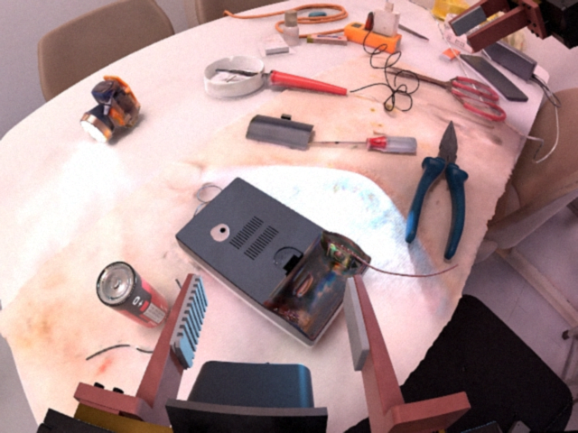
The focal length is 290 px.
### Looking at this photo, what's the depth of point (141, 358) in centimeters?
Approximately 18.6 centimeters.

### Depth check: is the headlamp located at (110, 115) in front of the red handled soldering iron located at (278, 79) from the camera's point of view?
Yes.

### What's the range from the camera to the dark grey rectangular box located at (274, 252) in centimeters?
Around 20.1 centimeters.

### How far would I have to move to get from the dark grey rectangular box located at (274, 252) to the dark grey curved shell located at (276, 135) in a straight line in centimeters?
I'd say 15.3 centimeters.

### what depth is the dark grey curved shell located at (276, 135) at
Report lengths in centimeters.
It's roughly 30.7 centimeters from the lens.

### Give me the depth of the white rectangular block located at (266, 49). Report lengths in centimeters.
About 43.3 centimeters.

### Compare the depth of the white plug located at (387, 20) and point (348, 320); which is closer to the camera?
It's point (348, 320).

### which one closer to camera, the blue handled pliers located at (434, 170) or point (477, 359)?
The blue handled pliers located at (434, 170) sits closer.

